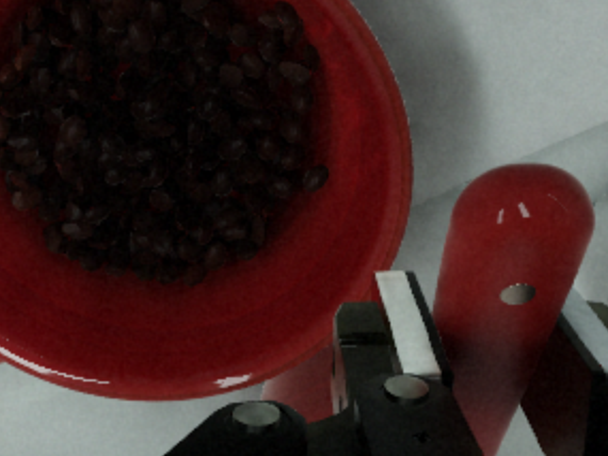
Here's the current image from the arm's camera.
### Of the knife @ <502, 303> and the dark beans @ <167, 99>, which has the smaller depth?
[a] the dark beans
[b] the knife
[b] the knife

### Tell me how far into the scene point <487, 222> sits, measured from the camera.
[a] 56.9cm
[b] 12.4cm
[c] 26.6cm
[b] 12.4cm

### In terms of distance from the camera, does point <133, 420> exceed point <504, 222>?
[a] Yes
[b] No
[a] Yes

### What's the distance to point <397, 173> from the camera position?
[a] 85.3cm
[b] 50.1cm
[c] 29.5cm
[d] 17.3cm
[c] 29.5cm

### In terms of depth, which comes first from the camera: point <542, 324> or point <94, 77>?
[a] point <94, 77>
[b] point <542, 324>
[b] point <542, 324>

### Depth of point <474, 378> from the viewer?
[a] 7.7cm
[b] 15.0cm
[b] 15.0cm

